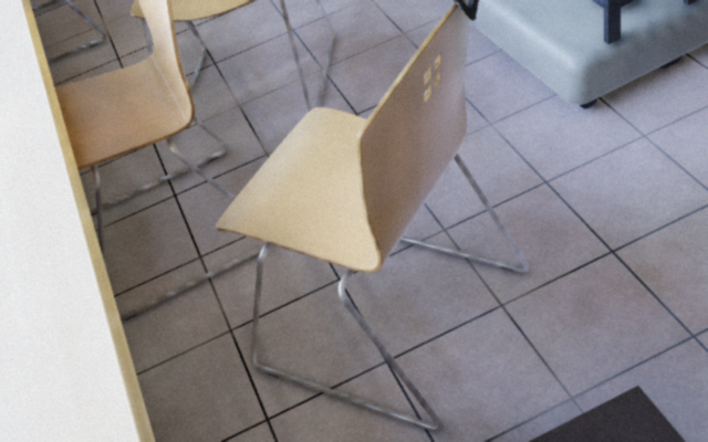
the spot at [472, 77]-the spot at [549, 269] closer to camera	the spot at [549, 269]
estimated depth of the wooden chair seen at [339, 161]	1.9 m
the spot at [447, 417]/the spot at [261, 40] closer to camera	the spot at [447, 417]
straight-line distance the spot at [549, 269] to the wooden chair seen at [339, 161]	0.6 m
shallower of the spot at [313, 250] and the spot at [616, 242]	the spot at [313, 250]
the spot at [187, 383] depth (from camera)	2.2 m
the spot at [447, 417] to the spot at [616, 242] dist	0.6 m
